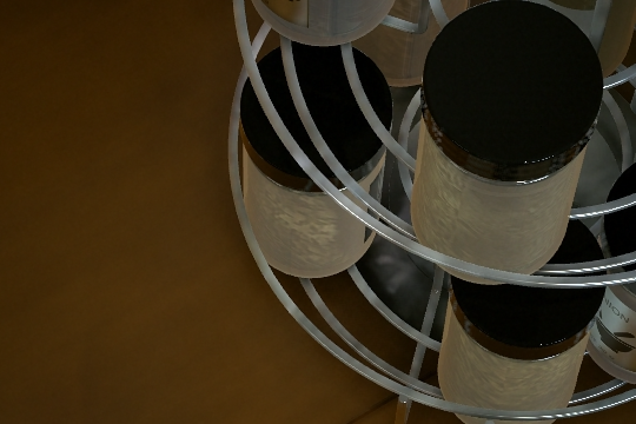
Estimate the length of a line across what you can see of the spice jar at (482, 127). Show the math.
Physical size ≈ 4.2 cm
Edge pixels: (421, 112), (585, 153)
Apparent size = √((585 − 421)² + (153 − 112)²) = 169 px
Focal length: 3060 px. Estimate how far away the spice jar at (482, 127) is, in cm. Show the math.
Depth = focal length × physical size / apparent size = 3060 × 4.2 / 169 = 76.0 cm
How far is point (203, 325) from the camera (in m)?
0.984
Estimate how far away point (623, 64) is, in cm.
101.9
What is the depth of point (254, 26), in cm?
102.1
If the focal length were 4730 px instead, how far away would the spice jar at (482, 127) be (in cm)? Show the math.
Depth = focal length × physical size / apparent size = 4730 × 4.2 / 169 = 117.6 cm
